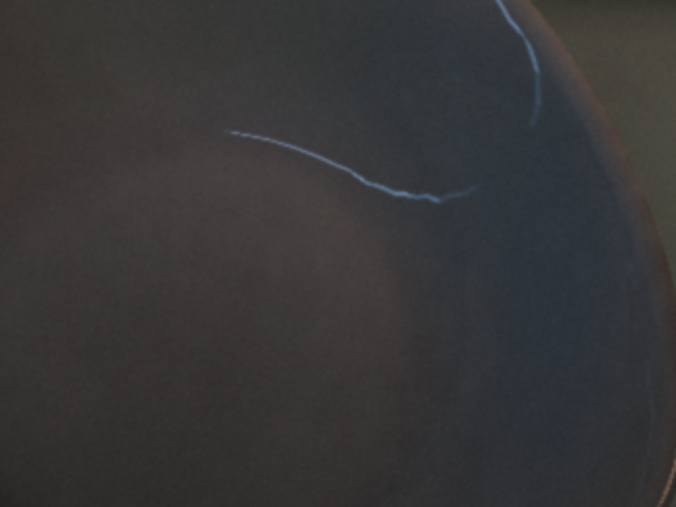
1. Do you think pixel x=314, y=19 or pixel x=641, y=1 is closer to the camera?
Pixel x=314, y=19
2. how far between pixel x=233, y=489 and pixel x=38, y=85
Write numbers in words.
Seven centimetres
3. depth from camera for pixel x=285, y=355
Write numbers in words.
Twenty-four centimetres
